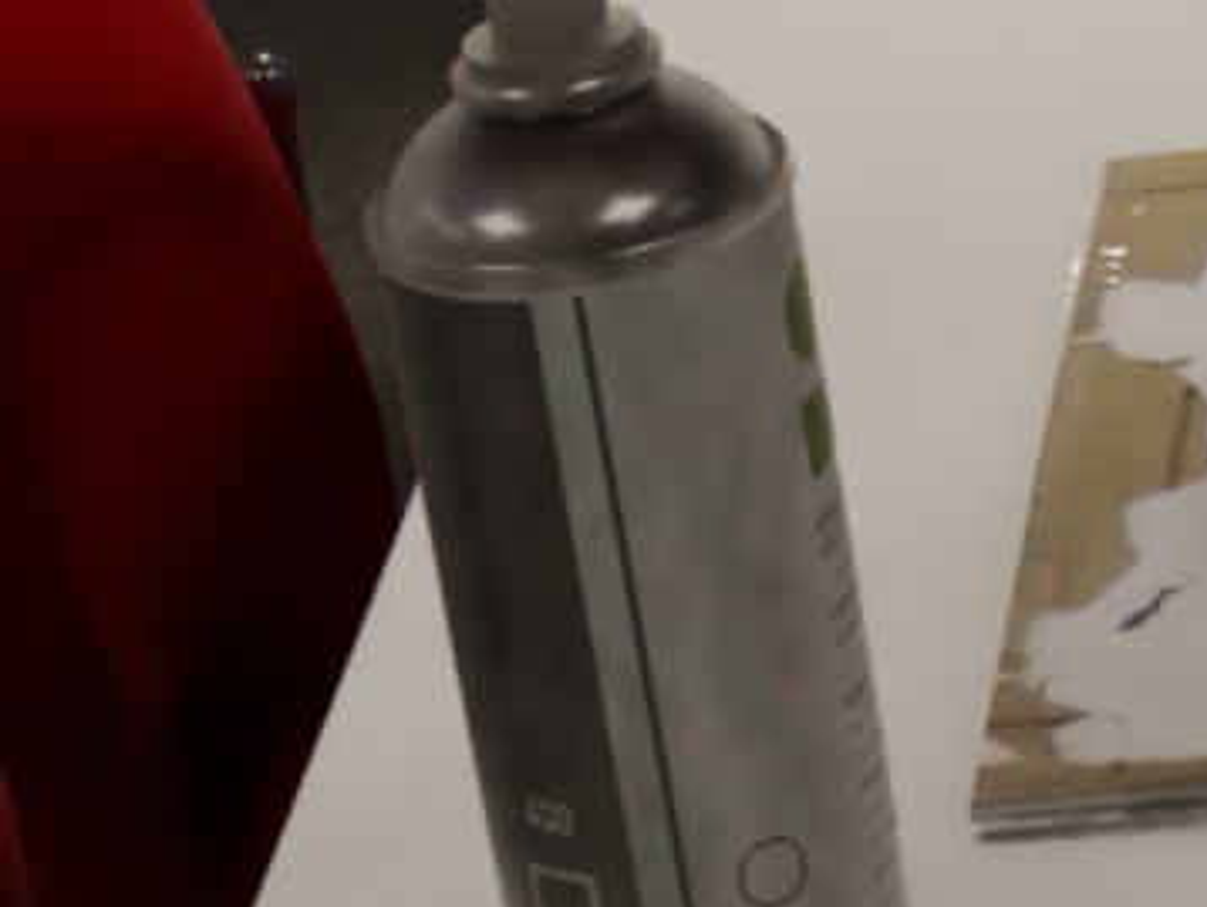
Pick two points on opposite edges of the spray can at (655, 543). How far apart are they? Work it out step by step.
Real span ~ 6.3 cm
Endpoints: (439, 579), (845, 512)
Span in pixels = sqrt((845 - 439)**2 + (579 - 512)**2) = 411 px
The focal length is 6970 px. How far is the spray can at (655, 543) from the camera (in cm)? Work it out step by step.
Distance from the camera = focal length * real span / span in pixels = 6970 * 6.3 / 411 = 106.8 cm
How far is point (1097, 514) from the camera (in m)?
1.259
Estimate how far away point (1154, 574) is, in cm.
123.2
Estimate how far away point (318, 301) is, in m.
1.776
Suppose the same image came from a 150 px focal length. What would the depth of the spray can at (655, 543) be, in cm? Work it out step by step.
Distance from the camera = focal length * real span / span in pixels = 150 * 6.3 / 411 = 2.3 cm
